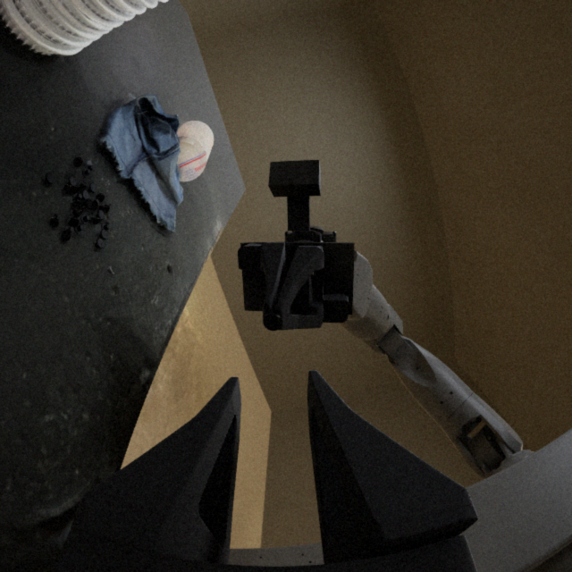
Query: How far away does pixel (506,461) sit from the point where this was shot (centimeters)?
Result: 39.0 centimeters
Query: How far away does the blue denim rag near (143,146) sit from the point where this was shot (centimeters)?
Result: 36.8 centimeters
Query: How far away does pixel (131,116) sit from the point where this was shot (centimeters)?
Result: 33.9 centimeters
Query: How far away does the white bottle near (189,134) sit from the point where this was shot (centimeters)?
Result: 45.0 centimeters
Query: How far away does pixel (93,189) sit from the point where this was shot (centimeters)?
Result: 26.1 centimeters
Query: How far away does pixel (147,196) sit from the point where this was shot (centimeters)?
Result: 37.5 centimeters
